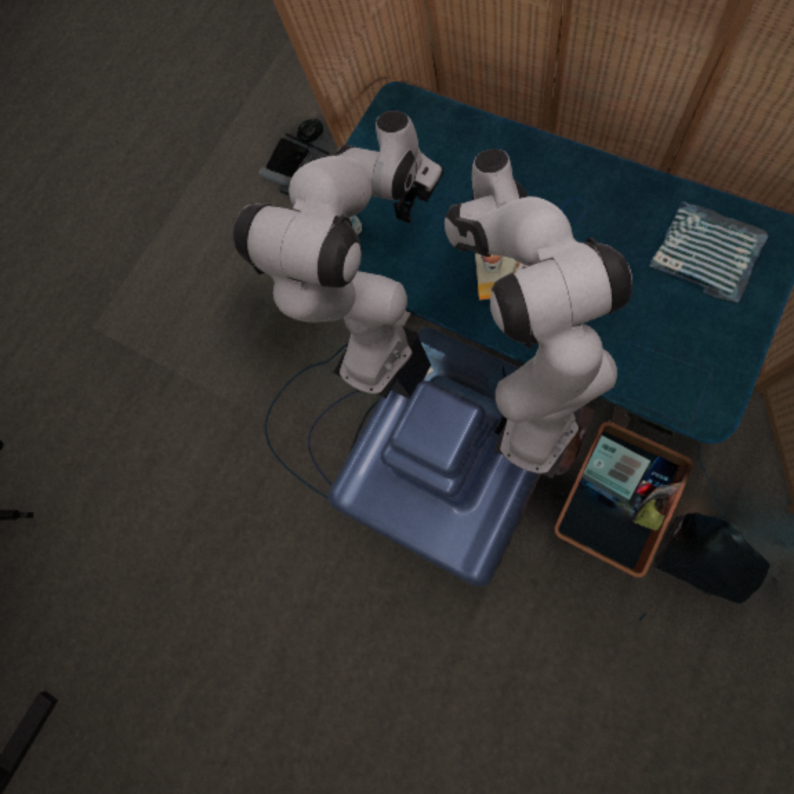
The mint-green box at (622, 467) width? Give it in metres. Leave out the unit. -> 0.17
